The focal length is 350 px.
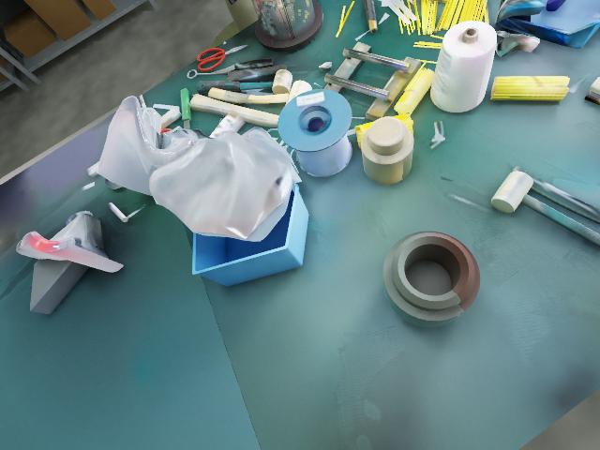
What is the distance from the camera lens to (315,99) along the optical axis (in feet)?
2.512

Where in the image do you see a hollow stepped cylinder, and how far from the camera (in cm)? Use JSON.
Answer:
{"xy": [423, 276], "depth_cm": 64.8}

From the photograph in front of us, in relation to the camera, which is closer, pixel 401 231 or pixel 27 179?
pixel 401 231

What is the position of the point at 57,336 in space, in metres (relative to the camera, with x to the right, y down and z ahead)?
(-0.586, 0.269, 0.853)

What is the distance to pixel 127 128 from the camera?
0.758m

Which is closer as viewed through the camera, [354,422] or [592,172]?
[354,422]

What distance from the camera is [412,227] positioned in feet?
2.455

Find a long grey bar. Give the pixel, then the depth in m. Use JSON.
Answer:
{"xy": [582, 210], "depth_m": 0.673}

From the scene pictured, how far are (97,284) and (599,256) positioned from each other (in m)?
1.087

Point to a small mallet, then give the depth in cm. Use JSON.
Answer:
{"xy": [284, 87], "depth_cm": 93.1}

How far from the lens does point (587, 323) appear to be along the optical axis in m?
0.613

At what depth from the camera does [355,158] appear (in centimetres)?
84.2

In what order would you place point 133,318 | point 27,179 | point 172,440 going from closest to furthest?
point 172,440, point 133,318, point 27,179

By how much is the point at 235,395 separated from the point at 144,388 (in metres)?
0.209

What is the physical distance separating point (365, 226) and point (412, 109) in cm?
30.5

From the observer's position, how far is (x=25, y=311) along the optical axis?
902mm

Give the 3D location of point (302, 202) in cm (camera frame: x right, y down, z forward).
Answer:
(0.5, -4.7, 75.0)

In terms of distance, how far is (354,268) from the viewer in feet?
2.441

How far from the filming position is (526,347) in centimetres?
62.1

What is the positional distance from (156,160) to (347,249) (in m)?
0.437
